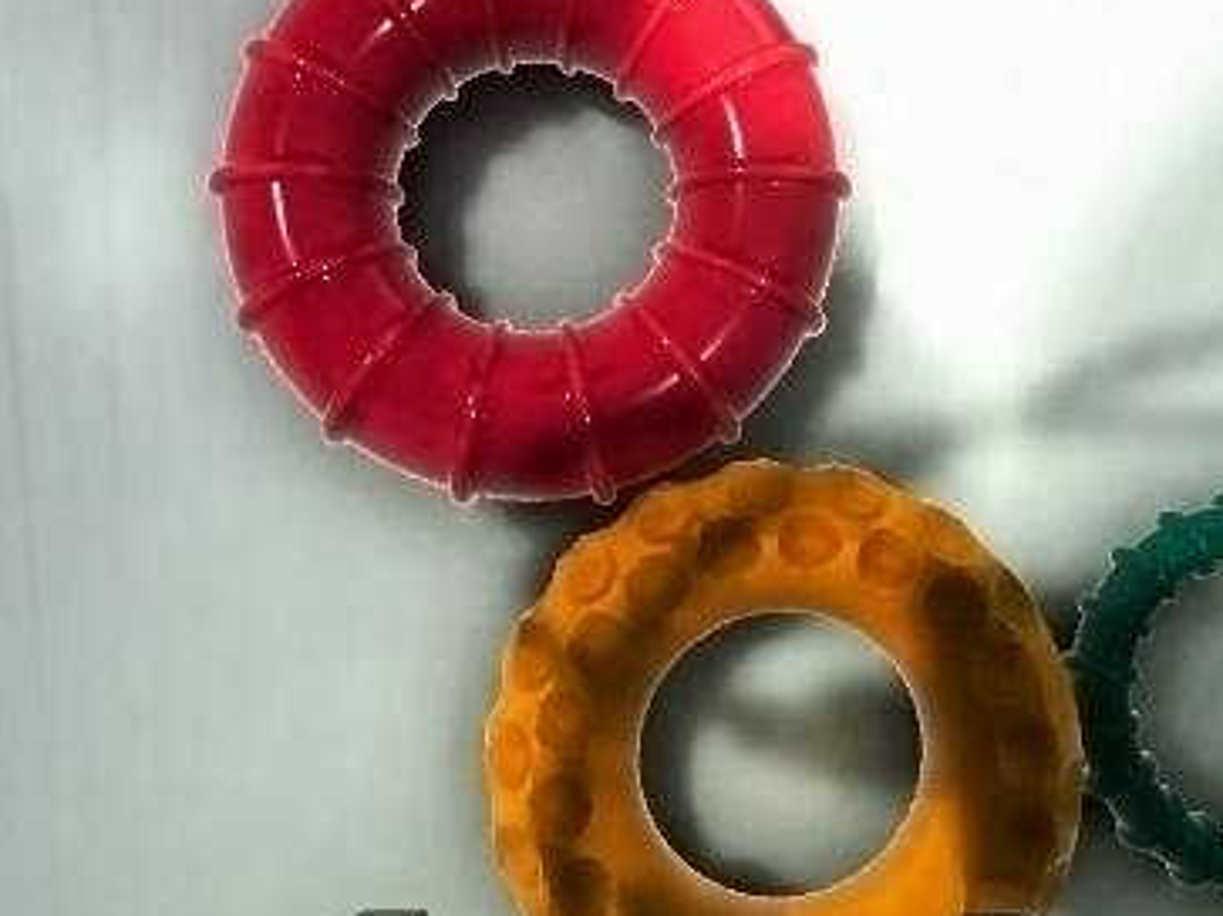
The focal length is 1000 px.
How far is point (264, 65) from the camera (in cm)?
14.3
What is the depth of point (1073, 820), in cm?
14.4
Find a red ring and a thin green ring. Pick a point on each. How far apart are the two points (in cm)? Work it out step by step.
Red ring: pixel (746, 62), depth ≈ 14.2 cm
Thin green ring: pixel (1130, 772), depth ≈ 15.2 cm
Difference in the image plane ≈ 12.1 cm
Depth difference = 15.2 − 14.2 = 1.0 cm
Distance = √(difference in the image plane² + depth difference²) = √(12.1² + 1.0²) = 12.1 cm
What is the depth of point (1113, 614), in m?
0.153
